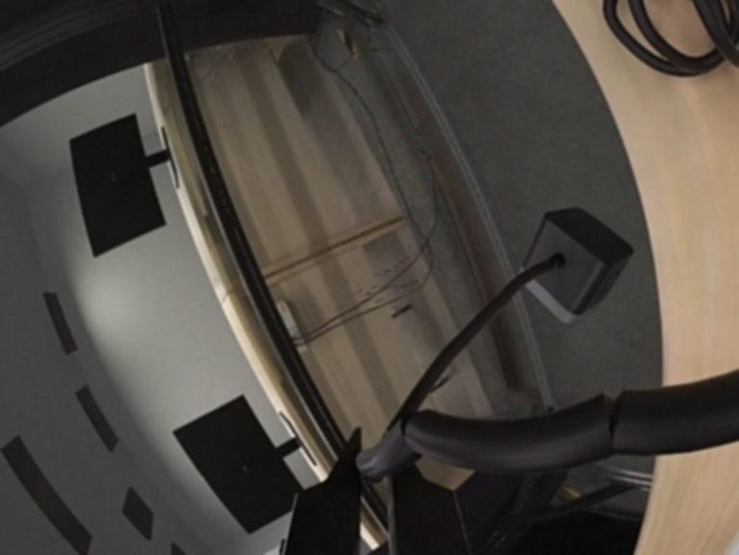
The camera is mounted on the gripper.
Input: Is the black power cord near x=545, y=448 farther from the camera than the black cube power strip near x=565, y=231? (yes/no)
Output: No
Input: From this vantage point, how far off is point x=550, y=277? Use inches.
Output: 7.9 in
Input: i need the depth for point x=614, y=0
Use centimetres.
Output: 8.3 cm
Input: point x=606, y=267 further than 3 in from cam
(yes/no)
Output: Yes
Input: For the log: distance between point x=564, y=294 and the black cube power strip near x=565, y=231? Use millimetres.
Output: 42 mm
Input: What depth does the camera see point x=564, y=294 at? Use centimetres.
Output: 19.3 cm
